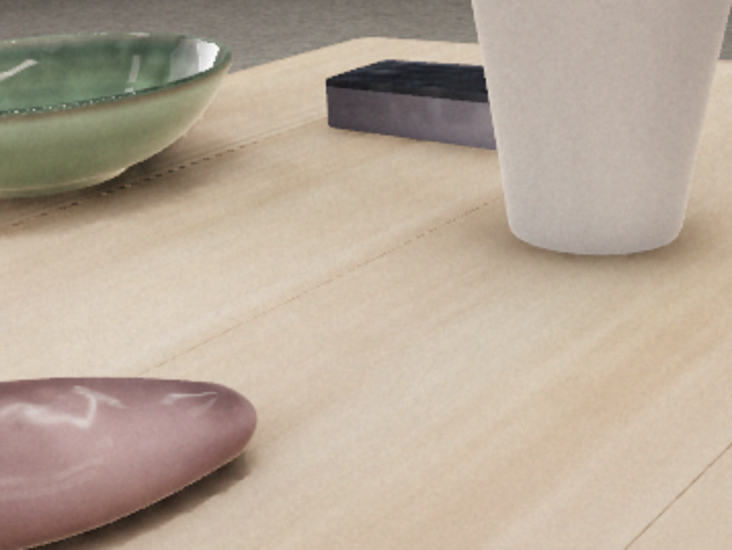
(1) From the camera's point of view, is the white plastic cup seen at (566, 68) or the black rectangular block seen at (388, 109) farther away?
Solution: Out of the black rectangular block seen at (388, 109) and the white plastic cup seen at (566, 68), the one further from the camera is the black rectangular block.
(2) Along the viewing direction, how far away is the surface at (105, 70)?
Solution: The photo places the surface at (105, 70) at a depth of 630 mm.
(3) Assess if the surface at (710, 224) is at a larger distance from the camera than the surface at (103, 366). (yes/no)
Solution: Yes.
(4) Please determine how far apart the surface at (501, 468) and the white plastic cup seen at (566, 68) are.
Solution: Measured point to point, the surface at (501, 468) and the white plastic cup seen at (566, 68) are 159 mm apart.
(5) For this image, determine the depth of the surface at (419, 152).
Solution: In camera coordinates, the surface at (419, 152) has a depth of 568 mm.
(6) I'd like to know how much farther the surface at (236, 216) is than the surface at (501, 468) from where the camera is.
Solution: The front-to-back separation from the surface at (501, 468) back to the surface at (236, 216) is 193 mm.
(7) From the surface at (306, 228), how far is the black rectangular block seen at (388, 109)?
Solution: The actual distance between the surface at (306, 228) and the black rectangular block seen at (388, 109) is close to 148 mm.
